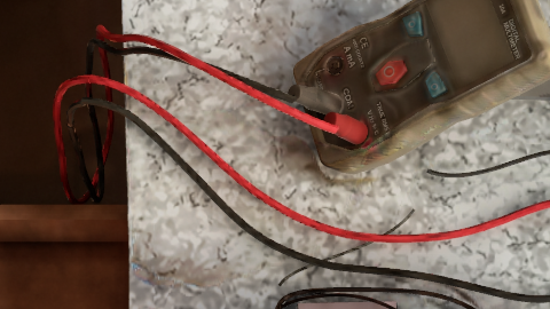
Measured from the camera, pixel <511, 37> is 24.6 inches away.
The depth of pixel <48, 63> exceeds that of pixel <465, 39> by 36.0 inches.
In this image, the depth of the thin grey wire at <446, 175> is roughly 26.5 inches.
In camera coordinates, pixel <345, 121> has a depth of 25.2 inches.
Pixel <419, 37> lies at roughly 25.5 inches from the camera.
